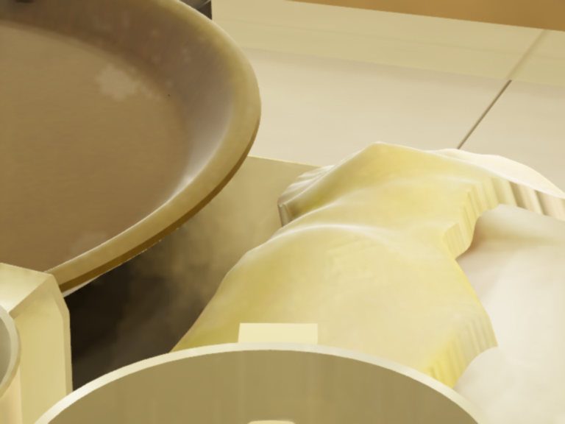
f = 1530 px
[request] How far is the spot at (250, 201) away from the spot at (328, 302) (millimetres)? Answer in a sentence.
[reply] The spot at (328, 302) lies at a distance from the spot at (250, 201) of about 146 mm.
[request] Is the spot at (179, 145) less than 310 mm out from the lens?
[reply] no
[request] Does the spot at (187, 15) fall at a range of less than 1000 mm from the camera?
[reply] yes
